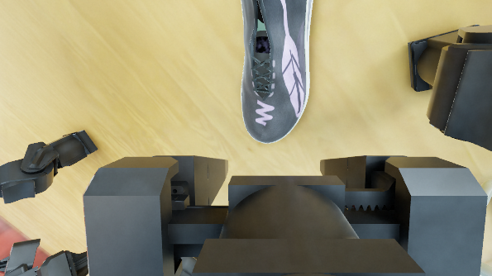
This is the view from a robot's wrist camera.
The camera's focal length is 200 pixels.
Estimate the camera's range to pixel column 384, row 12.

Looks like 251 mm.

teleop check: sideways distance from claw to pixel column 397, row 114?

Around 189 mm to the right.

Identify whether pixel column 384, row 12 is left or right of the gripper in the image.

Pixel column 384, row 12? right.

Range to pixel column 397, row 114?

Its depth is about 299 mm.

